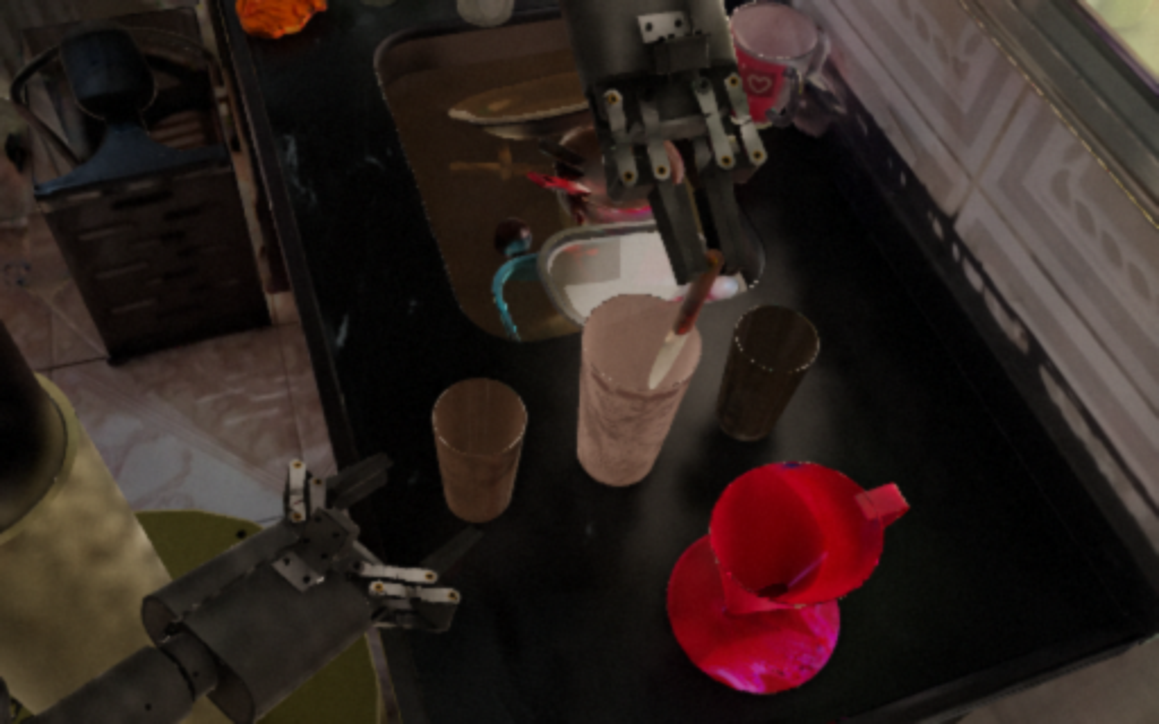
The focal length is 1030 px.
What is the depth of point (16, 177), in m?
1.93
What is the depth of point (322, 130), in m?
1.03
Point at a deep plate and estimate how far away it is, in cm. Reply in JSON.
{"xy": [539, 130], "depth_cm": 108.2}
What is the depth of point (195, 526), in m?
1.31
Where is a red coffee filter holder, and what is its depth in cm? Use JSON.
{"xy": [770, 575], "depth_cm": 75.8}
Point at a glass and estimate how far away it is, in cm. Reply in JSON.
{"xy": [788, 351], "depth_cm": 82.6}
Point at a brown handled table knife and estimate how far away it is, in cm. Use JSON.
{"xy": [680, 320], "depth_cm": 64.9}
